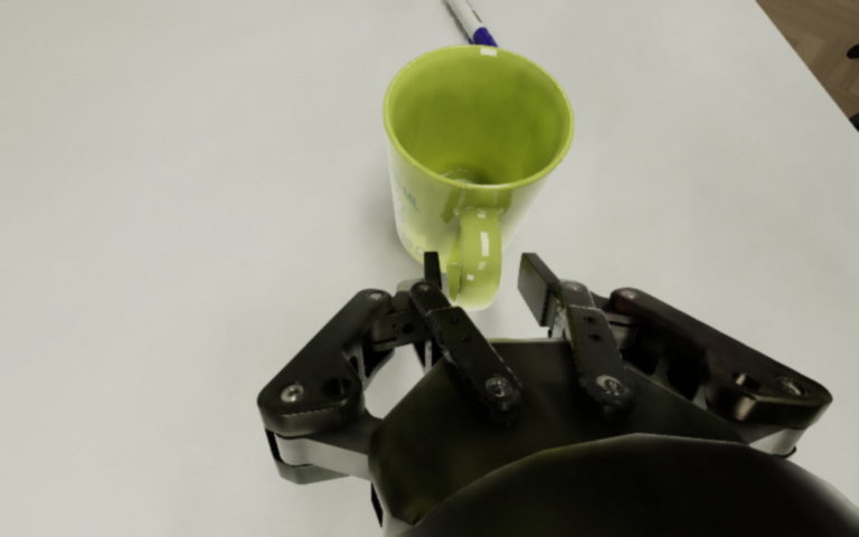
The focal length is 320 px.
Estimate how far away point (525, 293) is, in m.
0.161
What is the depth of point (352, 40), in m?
0.297
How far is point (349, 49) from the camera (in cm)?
29.2
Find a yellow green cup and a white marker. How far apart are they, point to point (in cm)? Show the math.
Yellow green cup: at (471, 195), depth ≈ 12.9 cm
White marker: at (472, 17), depth ≈ 29.3 cm
Difference in the image plane ≈ 20.1 cm
Depth difference = 29.3 − 12.9 = 16.4 cm
Straight-line distance = √(difference in the image plane² + depth difference²) = √(20.1² + 16.4²) = 25.9 cm
